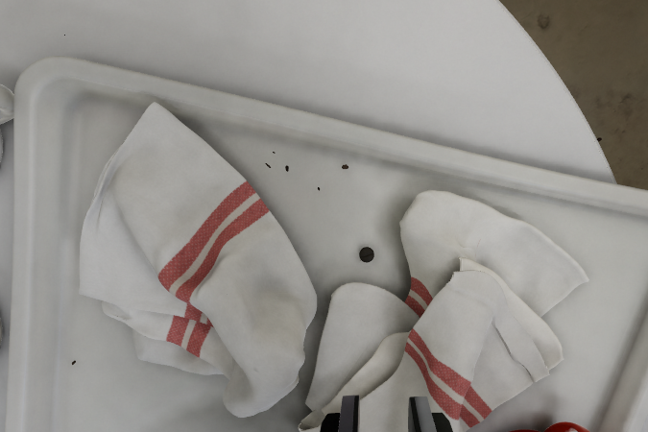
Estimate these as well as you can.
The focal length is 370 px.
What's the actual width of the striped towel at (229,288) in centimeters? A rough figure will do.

Maybe 16 cm.

